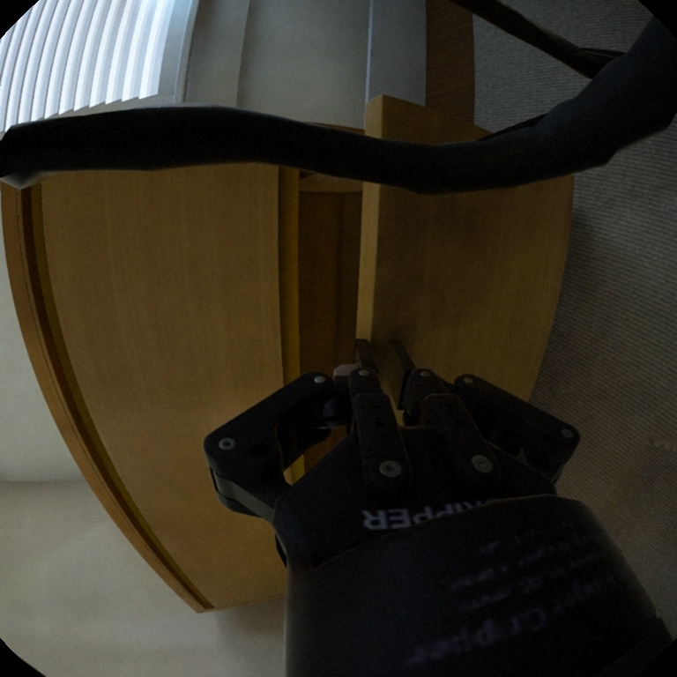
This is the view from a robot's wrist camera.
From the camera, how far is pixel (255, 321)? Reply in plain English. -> 0.271 m from the camera.
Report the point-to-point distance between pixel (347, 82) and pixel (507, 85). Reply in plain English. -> approx 0.420 m
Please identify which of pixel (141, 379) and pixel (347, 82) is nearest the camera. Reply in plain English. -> Pixel (141, 379) is nearer the lens.
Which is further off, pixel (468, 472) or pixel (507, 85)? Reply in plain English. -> Pixel (507, 85), by depth.
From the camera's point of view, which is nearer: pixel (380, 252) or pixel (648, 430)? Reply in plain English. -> Pixel (380, 252), I think.
